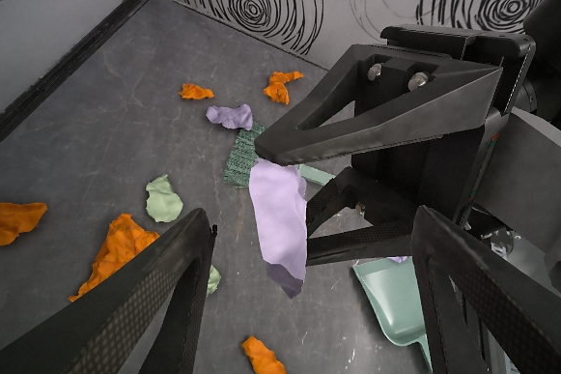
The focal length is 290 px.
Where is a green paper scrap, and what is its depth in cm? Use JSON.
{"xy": [169, 208], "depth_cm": 39.6}
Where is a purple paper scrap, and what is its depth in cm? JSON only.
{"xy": [279, 187], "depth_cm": 8.0}
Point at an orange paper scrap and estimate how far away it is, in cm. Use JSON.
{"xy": [263, 365], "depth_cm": 34.6}
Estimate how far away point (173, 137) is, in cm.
45.3
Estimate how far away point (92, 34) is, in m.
0.512
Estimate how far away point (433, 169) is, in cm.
13.4
